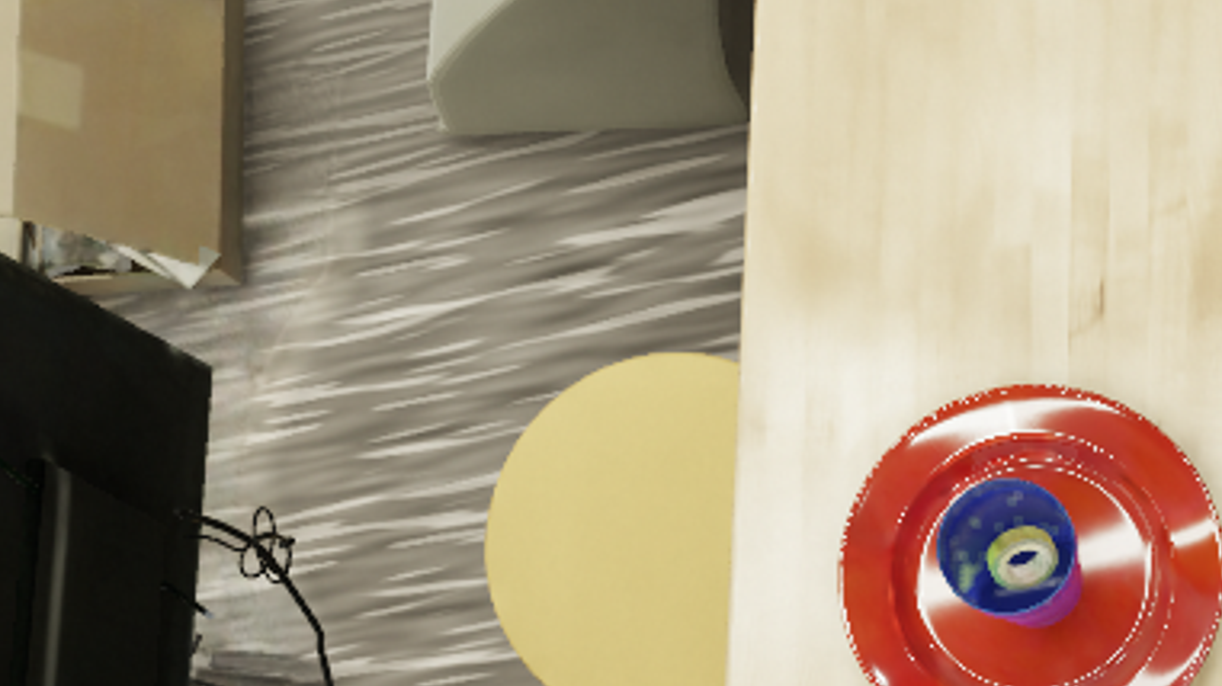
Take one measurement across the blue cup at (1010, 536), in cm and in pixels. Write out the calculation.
True span: about 9.6 cm
Edges: (1010, 477), (1010, 621)
Span in the image = 621 - 477 = 144 px
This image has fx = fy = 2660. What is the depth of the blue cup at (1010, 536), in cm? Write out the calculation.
Distance from the camera = focal length * true span / span in the image = 2660 * 9.6 / 144 = 177.3 cm
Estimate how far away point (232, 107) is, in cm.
305.3
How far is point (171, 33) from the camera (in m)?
2.981
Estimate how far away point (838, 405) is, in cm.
187.6
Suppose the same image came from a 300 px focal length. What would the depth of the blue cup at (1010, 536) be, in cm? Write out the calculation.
Distance from the camera = focal length * true span / span in the image = 300 * 9.6 / 144 = 20.0 cm
